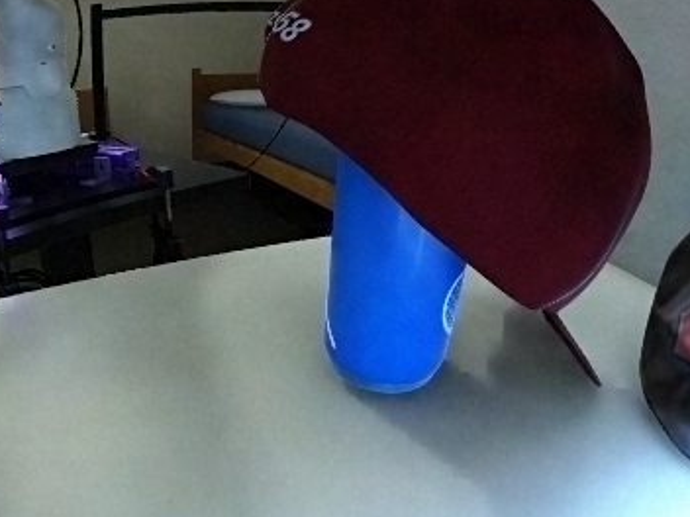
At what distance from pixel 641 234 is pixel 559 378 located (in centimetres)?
27.0

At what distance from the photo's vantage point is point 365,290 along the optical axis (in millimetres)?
233

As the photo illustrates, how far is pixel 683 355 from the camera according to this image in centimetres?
26.0

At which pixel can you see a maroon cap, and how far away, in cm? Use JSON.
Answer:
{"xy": [471, 89], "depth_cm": 16.0}

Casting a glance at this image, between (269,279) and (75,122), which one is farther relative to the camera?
(75,122)

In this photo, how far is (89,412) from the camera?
0.706 feet

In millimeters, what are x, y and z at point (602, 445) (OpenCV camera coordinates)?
(141, 94, 232)

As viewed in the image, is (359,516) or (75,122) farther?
(75,122)

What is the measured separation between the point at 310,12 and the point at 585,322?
0.305m

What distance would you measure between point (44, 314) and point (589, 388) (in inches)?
14.15

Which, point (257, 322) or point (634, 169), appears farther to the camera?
point (257, 322)

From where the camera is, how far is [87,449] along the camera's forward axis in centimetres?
19.2

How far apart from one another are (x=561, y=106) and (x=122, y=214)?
60.7 centimetres

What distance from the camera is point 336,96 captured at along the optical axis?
17.7 centimetres

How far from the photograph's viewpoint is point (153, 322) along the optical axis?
0.300m

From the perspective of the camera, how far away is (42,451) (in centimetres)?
18.6

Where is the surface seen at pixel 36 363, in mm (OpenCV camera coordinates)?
(-177, 56, 245)

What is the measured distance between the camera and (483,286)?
15.70 inches
